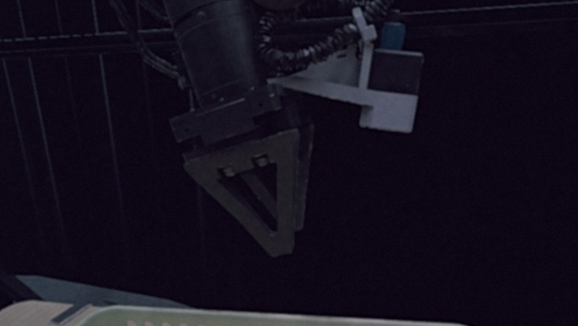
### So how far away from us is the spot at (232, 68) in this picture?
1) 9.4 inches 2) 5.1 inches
1)

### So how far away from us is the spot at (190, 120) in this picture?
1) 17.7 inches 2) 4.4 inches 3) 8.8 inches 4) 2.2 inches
3)

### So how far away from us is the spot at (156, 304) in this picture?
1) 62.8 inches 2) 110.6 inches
1)

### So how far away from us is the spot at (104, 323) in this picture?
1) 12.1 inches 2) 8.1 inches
1)

